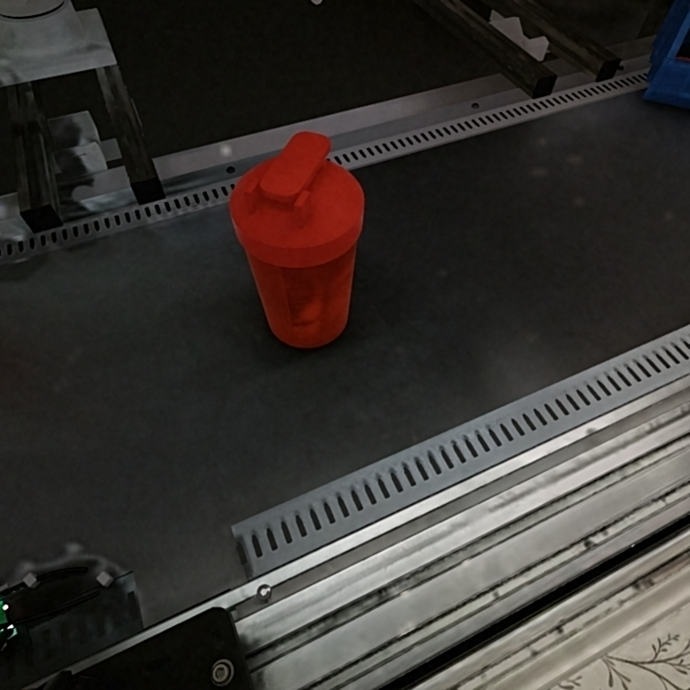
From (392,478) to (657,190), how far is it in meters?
0.473

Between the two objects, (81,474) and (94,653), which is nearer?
(94,653)

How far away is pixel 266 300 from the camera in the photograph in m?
0.380

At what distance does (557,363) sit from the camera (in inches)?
16.57

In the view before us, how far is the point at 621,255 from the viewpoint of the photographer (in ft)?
1.619

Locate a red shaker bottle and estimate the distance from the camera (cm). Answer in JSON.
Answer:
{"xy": [291, 251], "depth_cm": 30.7}

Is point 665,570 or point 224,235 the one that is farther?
point 224,235

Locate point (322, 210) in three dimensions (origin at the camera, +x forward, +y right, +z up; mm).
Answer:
(304, -14, 86)

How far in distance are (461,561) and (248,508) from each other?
0.521 ft

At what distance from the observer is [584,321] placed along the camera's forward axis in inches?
17.58

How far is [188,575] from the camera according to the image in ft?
1.068

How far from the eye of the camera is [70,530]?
1.118 ft

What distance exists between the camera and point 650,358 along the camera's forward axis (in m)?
0.420

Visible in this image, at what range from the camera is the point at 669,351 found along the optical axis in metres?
0.425

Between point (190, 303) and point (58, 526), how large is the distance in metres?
0.213

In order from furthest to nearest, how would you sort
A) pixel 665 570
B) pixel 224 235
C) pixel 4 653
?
pixel 224 235, pixel 665 570, pixel 4 653

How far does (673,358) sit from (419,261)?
9.68 inches

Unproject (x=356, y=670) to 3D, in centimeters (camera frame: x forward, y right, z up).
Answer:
(30.2, 0.7, -20.8)
